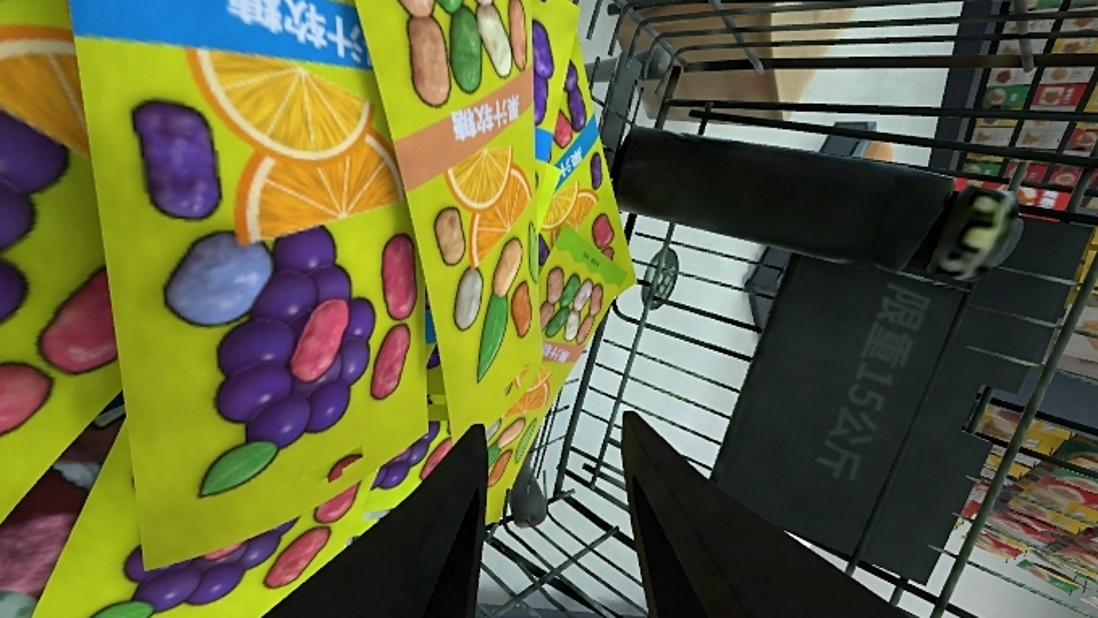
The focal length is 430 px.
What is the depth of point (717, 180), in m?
0.293
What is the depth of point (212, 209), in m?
0.102
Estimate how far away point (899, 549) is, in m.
0.310
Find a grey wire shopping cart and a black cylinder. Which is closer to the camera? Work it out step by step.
Grey wire shopping cart: pixel (898, 385), depth ≈ 30.5 cm
Black cylinder: pixel (836, 190), depth ≈ 26.3 cm
Depths: 26.3 < 30.5
Closer: black cylinder
